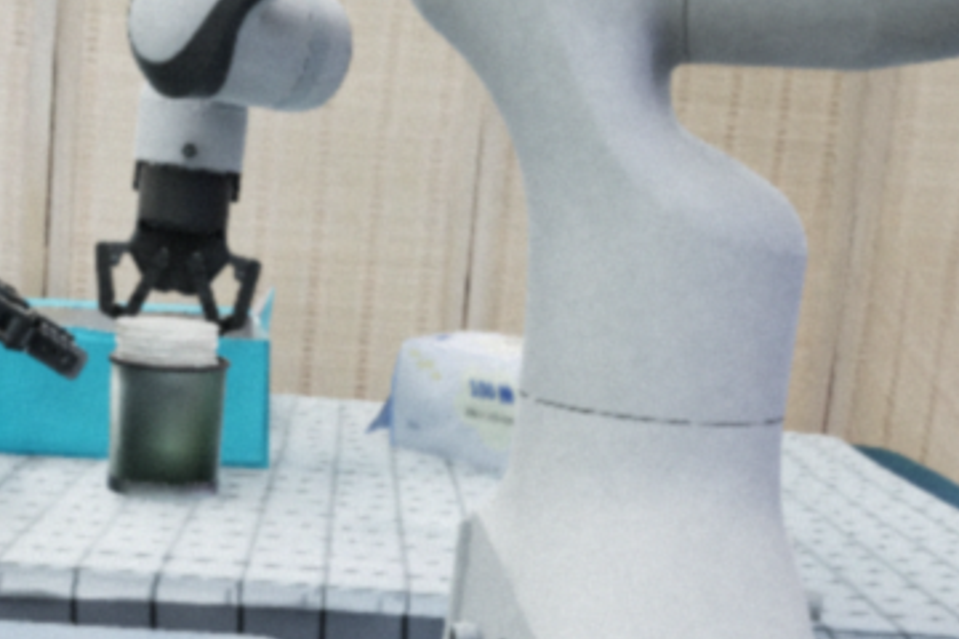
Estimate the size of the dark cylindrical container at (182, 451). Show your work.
Real size: about 9.4 cm
Edges: (163, 500), (170, 365)
Size in pixels = sqrt((170 - 163)^2 + (500 - 365)^2) = 135 px
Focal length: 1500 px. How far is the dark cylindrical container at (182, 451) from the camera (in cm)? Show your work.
Distance = focal length * real size / size in pixels = 1500 * 9.4 / 135 = 104.4 cm
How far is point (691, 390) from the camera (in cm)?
57.6
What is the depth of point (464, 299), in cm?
169.9
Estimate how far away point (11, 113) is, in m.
1.584
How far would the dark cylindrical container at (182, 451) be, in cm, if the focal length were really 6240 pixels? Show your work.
Distance = focal length * real size / size in pixels = 6240 * 9.4 / 135 = 434.5 cm
